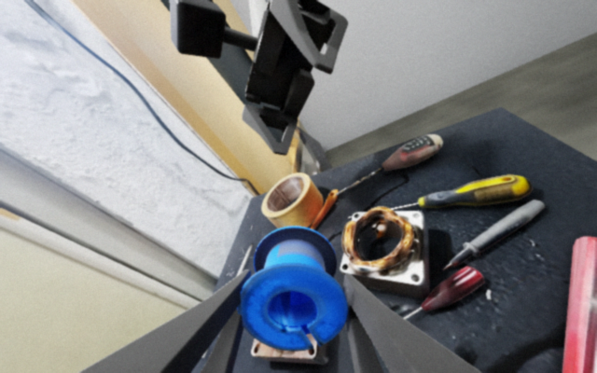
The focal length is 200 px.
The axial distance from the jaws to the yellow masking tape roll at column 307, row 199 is 21.7 cm.
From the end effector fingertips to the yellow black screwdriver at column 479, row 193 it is 22.2 cm.
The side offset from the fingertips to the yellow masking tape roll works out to 1.0 cm to the right.
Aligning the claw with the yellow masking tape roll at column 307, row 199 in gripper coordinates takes 1.0 cm to the right and 3.5 cm down.
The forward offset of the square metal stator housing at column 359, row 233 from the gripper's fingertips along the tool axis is 12.5 cm.
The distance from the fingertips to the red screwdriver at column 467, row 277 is 16.6 cm.
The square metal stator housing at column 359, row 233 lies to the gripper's right.
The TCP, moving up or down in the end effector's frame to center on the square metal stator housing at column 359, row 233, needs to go 4.3 cm down.
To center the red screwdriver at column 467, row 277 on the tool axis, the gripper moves 14.8 cm to the right and 4.7 cm down.
